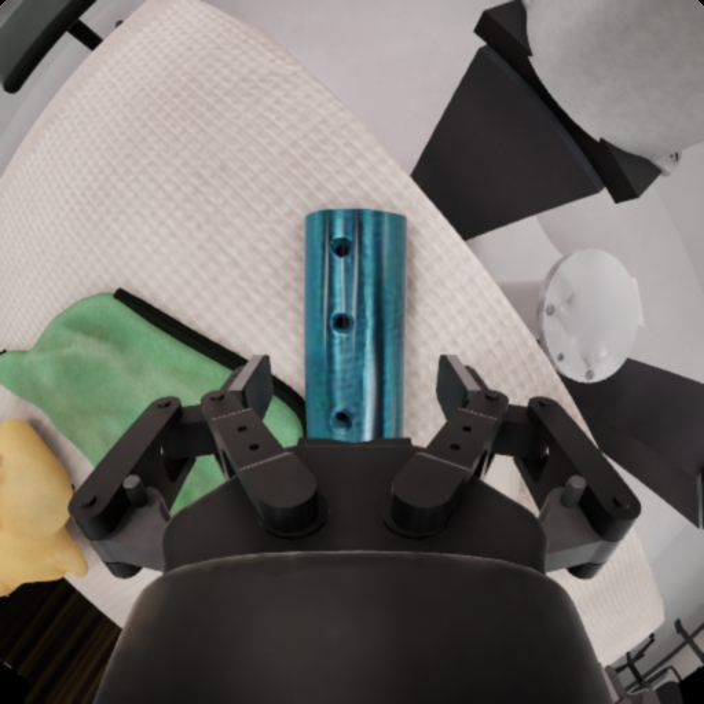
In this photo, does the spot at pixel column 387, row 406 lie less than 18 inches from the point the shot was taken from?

Yes.

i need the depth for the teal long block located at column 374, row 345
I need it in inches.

7.0 inches.

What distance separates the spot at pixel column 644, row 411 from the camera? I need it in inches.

15.2 inches.

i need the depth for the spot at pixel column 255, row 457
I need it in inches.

2.9 inches.

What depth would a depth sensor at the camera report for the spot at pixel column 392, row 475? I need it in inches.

3.0 inches.

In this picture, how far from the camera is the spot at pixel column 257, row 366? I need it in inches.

5.3 inches.

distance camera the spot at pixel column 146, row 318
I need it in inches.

7.6 inches.

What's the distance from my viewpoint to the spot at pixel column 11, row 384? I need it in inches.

7.7 inches.

